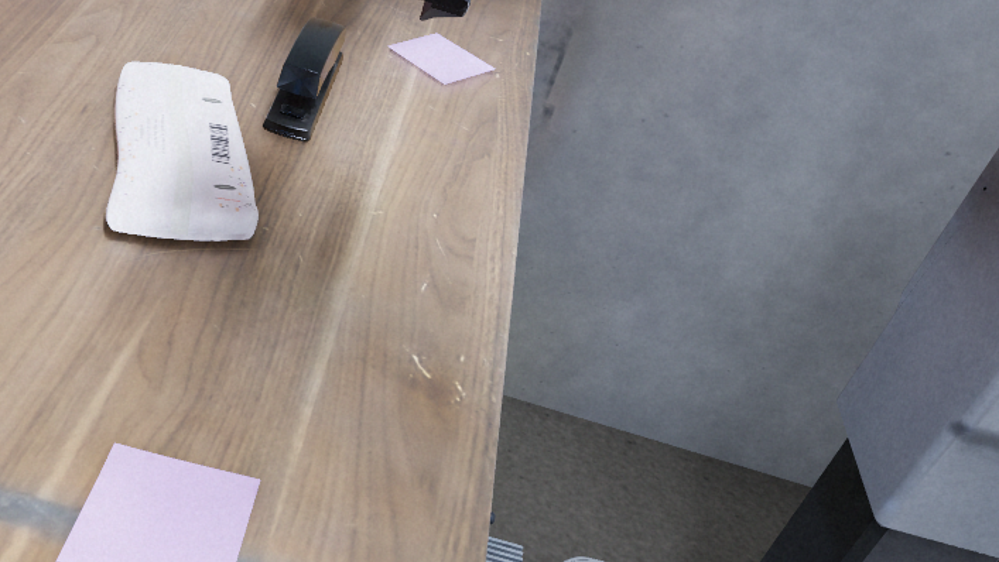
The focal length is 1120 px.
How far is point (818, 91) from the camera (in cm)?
166.7
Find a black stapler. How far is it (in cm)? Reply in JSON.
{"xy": [312, 55], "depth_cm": 85.4}
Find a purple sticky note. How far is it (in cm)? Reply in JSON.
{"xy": [199, 524], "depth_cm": 54.6}
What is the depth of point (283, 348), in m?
0.668
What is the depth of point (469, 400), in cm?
67.5
